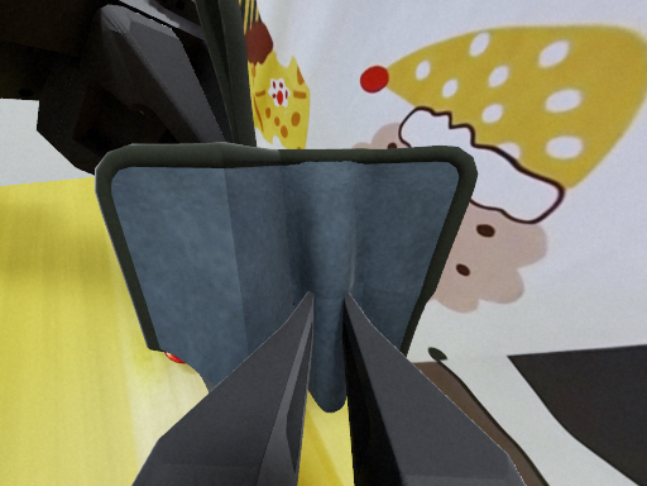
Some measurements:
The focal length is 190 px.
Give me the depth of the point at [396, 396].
I'd say 4.2 centimeters.
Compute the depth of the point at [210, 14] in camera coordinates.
Maybe 4.5 centimeters.
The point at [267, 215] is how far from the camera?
Somewhere near 7.1 centimeters.
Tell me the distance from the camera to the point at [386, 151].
Estimated at 8.3 centimeters.
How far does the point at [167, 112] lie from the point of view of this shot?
6.5 centimeters from the camera.
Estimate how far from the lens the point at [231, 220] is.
The depth is 5.1 centimeters.
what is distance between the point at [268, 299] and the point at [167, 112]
Roughly 7.3 centimeters.
